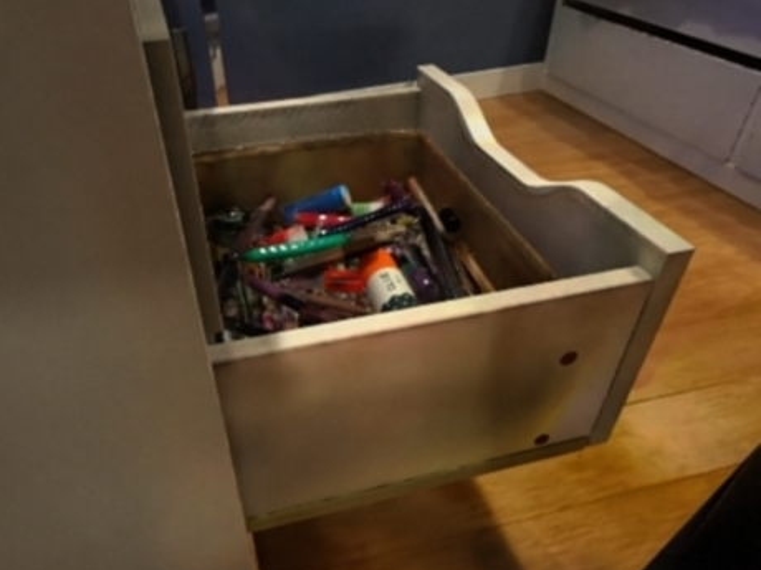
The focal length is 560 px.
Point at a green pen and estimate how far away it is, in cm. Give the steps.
Pixel: (303, 250)
Edges: (240, 256), (405, 227)
Size in pixels = √((405 − 240)² + (256 − 227)²) = 168 px
Physical size ≈ 11.2 cm
Distance from the camera = focal length × physical size / size in pixels = 560 × 11.2 / 168 = 37.3 cm
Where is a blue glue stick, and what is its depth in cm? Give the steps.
Pixel: (326, 202)
Edges: (284, 216), (348, 194)
Size in pixels = √((348 − 284)² + (216 − 194)²) = 68 px
Physical size ≈ 5.2 cm
Distance from the camera = focal length × physical size / size in pixels = 560 × 5.2 / 68 = 42.8 cm
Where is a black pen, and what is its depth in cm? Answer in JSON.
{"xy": [439, 251], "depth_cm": 36.7}
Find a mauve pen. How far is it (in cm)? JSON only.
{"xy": [277, 293], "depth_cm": 34.9}
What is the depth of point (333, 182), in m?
0.46
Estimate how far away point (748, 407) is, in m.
0.83
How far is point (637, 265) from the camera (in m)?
0.28
